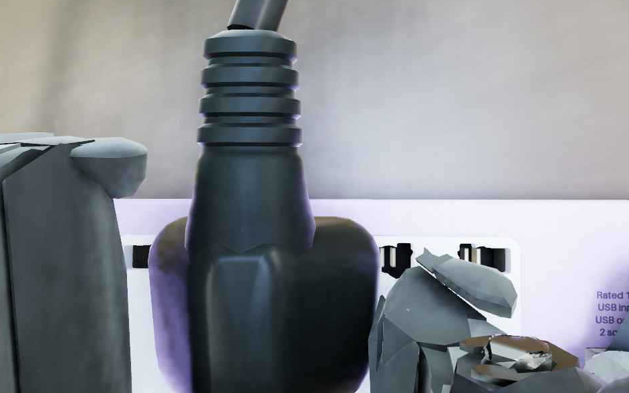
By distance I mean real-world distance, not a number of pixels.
Any idea how far point (230,349) is from point (116,272)?
~1.9cm
Please determine whether point (475,180) is closer to the camera than point (88,252). Write 1 for yes and 0 for no.
0
What is the distance between the camera and point (345,342)?
~9.4cm
Checking: how far is point (116,272) from my camera right now?
~8.9cm
Could you estimate how far point (446,187) is from the camera?
~17.1cm
What's the camera depth reading for point (230,349)?
~8.4cm
